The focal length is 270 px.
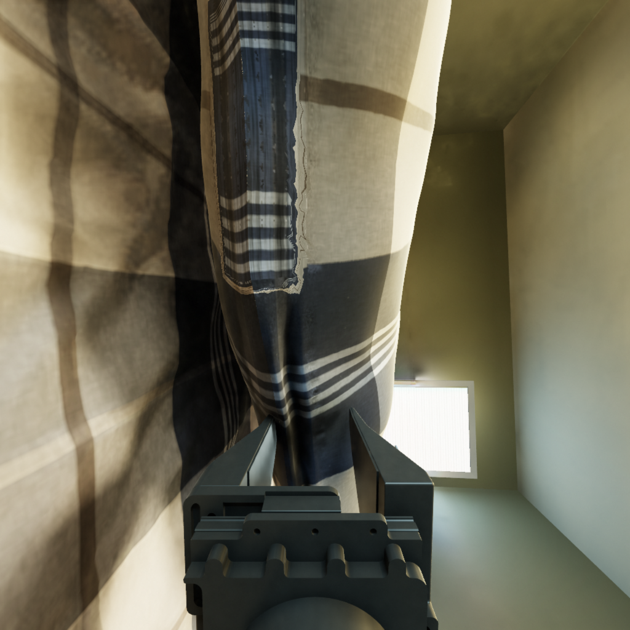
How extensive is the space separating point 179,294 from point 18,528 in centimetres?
13.9

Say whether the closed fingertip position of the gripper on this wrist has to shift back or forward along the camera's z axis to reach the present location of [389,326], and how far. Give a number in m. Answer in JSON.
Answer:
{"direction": "forward", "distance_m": 0.032}

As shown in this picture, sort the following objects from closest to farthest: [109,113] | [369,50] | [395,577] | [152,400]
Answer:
[395,577] < [369,50] < [109,113] < [152,400]

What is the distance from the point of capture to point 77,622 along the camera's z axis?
0.12 meters

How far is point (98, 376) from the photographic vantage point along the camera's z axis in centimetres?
13.3

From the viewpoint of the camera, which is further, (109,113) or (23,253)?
(109,113)

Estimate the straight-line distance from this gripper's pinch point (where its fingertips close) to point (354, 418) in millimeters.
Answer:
30

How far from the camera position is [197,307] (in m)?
0.23

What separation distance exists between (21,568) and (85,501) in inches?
1.03

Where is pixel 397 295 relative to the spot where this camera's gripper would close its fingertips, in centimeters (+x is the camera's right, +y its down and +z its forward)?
(6.6, -8.5, 2.8)

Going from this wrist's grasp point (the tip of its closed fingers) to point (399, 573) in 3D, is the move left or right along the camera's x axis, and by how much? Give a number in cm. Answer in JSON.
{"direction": "right", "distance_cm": 2.8}

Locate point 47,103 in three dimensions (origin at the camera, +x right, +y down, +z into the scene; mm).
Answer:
(-107, -84, 109)

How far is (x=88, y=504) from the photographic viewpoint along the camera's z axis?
0.12 metres

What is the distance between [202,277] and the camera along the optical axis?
9.25 inches

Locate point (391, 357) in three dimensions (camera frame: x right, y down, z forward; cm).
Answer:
(6.8, 3.8, 24.2)

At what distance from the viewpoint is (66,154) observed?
120 mm

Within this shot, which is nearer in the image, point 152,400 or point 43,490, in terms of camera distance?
point 43,490

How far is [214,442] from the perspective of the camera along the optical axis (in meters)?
0.24

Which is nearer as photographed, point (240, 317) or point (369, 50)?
point (369, 50)

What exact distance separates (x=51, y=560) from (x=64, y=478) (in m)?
0.03

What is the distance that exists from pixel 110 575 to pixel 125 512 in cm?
2.5

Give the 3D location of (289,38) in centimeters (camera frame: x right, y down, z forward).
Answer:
(-1.0, -10.7, 10.6)

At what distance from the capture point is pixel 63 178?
4.73 inches

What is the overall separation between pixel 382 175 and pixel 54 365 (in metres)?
0.18

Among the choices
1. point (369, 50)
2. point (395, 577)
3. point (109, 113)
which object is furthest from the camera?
point (109, 113)

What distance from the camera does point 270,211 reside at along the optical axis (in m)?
0.12
